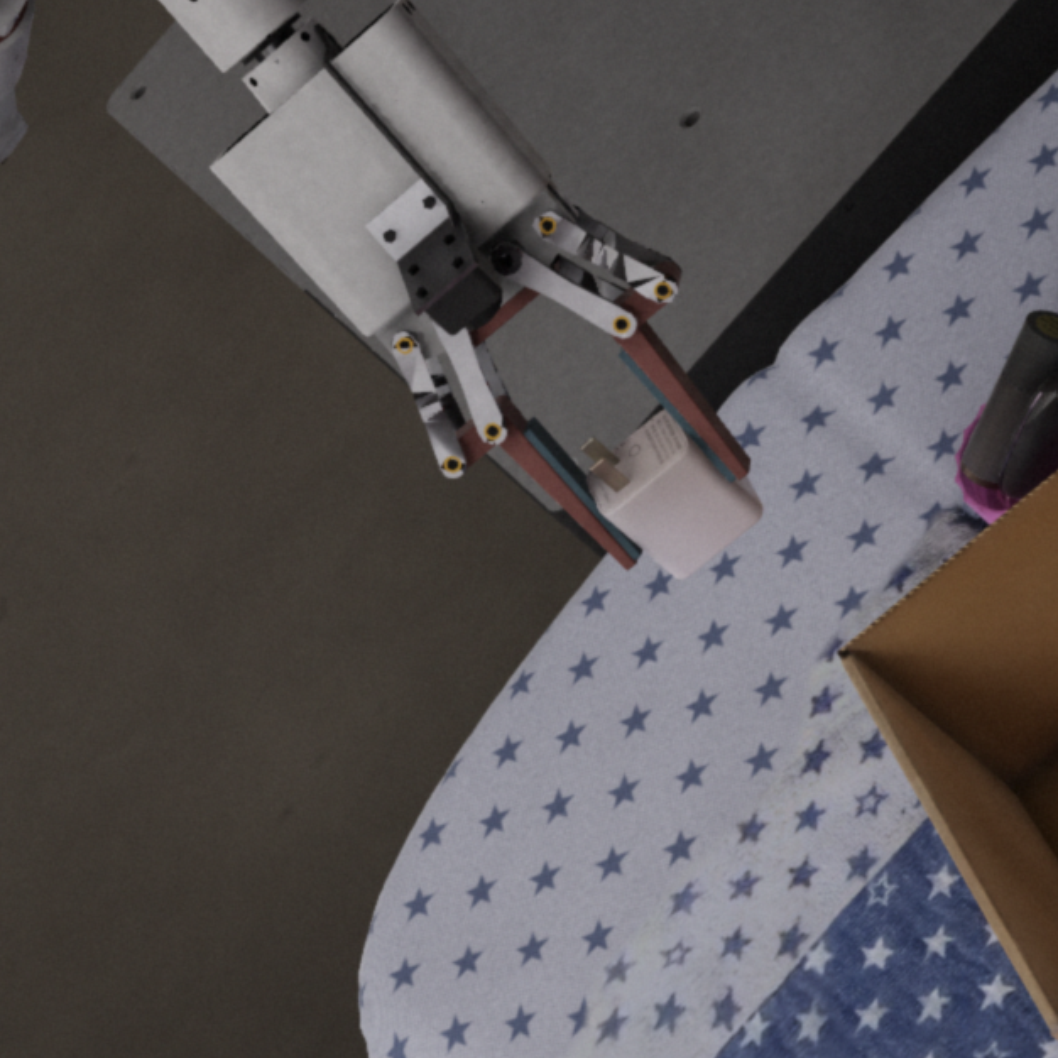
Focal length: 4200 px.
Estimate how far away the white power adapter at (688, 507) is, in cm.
148.4
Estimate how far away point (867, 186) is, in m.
1.893
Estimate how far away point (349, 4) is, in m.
2.259
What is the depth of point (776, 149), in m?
1.943
